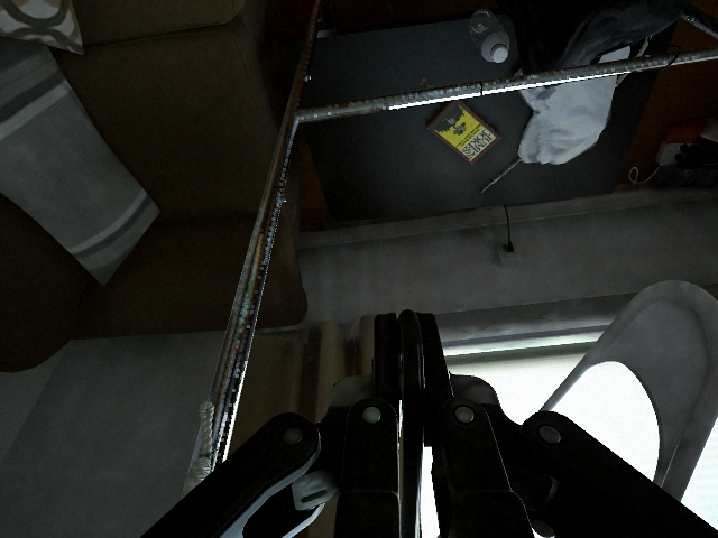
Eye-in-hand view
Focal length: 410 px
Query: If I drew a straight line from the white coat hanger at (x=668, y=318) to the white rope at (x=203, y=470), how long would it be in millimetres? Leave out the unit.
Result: 281
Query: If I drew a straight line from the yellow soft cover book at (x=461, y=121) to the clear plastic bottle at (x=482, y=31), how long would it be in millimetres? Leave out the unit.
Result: 274
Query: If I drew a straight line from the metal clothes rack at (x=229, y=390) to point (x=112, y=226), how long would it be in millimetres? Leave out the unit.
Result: 1070
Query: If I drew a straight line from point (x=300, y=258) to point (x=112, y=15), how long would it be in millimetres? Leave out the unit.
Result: 1091
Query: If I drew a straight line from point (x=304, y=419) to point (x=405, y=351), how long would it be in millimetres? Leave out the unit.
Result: 32
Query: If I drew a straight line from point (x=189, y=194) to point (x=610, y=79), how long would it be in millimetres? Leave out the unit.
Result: 1212
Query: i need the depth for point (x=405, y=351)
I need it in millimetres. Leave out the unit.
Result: 112
